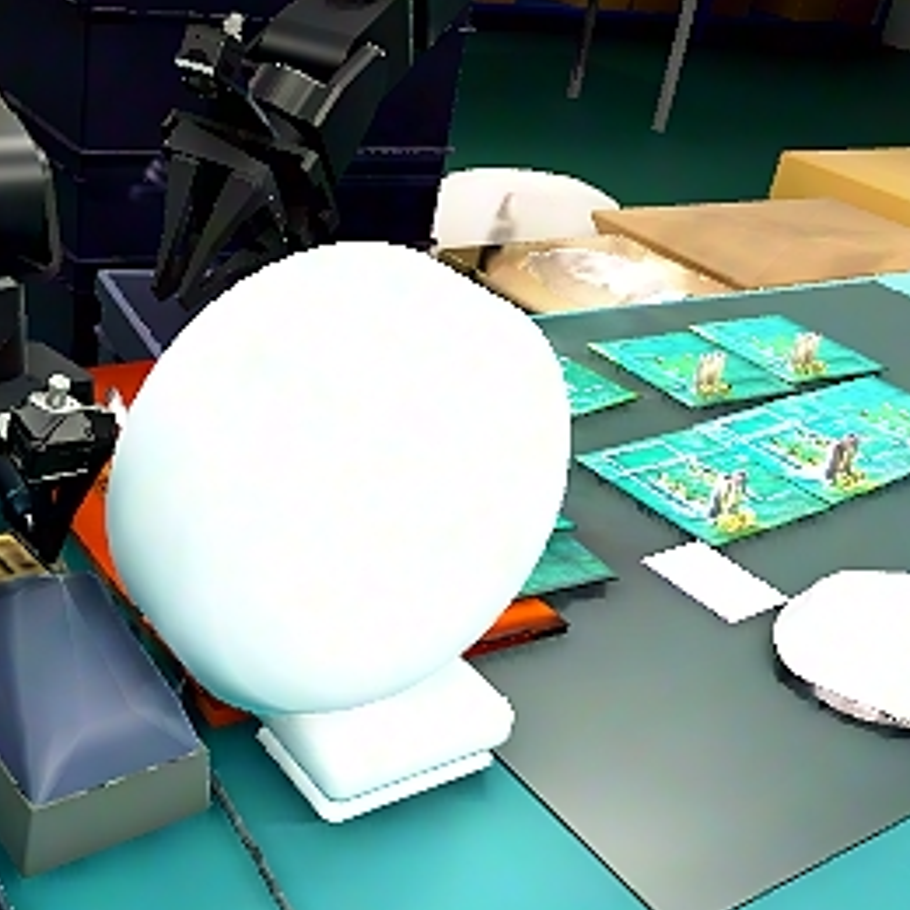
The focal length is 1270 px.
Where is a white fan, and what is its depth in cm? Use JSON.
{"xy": [285, 533], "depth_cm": 47.1}
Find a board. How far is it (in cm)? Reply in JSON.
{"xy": [698, 502], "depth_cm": 82.9}
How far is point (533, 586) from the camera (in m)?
0.70
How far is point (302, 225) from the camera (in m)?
0.74
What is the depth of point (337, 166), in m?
0.76
